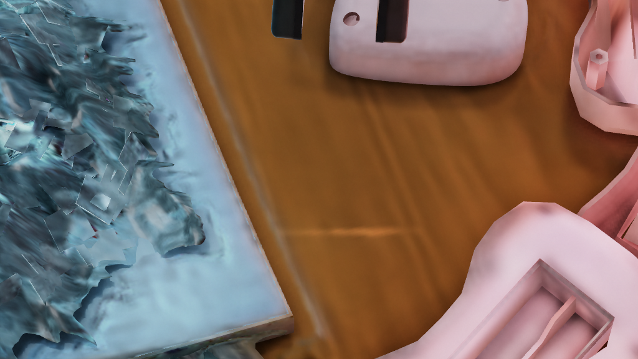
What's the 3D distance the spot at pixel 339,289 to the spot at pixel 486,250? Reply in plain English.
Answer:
Around 0.047 m.
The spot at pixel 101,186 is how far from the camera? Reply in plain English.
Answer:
The depth is 0.639 m.
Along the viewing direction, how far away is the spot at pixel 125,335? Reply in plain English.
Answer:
The camera is 0.622 m from the spot at pixel 125,335.
